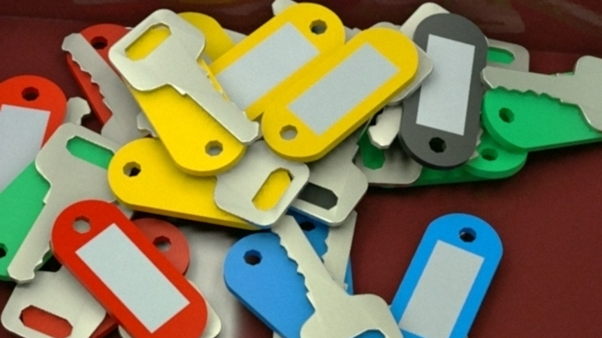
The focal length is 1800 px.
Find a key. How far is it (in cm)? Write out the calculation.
Pixel: (288, 284)
Opposite edges: (281, 337), (334, 279)
Size in the image = √((334 − 281)² + (337 − 279)²) = 79 px
True size ≈ 2.1 cm
Depth = focal length × true size / size in the image = 1800 × 2.1 / 79 = 47.8 cm
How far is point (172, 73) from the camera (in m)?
0.492
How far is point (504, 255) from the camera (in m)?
0.495
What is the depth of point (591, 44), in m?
0.531
